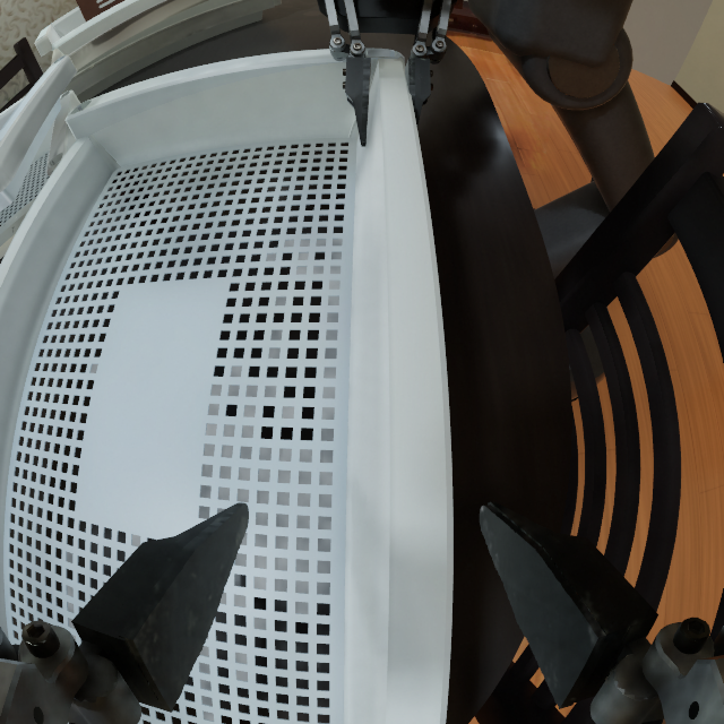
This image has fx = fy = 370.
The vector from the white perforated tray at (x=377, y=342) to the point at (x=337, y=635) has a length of 13.5 cm.
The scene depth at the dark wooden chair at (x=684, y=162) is 14.3 cm.
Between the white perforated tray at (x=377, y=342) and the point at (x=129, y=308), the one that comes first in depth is the white perforated tray at (x=377, y=342).
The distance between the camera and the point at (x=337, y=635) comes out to 14.1 cm.
